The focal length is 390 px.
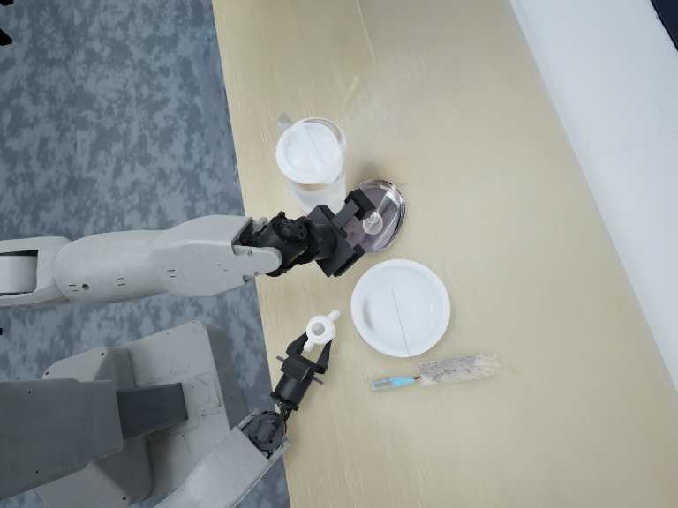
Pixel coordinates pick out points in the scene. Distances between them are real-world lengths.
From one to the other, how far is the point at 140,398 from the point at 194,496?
1.776 feet

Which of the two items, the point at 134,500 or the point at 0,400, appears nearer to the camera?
the point at 0,400

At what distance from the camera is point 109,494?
3.593ft

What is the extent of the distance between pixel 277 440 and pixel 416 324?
356 millimetres

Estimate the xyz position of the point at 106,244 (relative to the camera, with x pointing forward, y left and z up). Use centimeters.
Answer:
(53.4, 32.2, 1.3)

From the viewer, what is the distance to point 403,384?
78.9cm

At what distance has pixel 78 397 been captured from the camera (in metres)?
0.809

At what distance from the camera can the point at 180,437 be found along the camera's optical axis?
1253 millimetres

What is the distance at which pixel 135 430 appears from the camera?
3.226 ft

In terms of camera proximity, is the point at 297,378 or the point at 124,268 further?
the point at 297,378

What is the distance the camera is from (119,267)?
0.521 metres

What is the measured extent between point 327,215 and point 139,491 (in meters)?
1.091

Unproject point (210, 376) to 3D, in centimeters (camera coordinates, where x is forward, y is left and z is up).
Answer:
(130.2, 43.3, -41.2)

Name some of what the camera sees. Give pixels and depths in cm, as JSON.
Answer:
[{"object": "white round dish", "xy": [381, 334], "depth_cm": 82.0}, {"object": "bottle brush", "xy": [483, 367], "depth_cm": 76.7}]

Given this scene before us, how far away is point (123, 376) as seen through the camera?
1255 mm

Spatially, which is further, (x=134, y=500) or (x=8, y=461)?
(x=134, y=500)

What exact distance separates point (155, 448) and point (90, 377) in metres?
0.315

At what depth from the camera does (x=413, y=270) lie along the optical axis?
814 mm
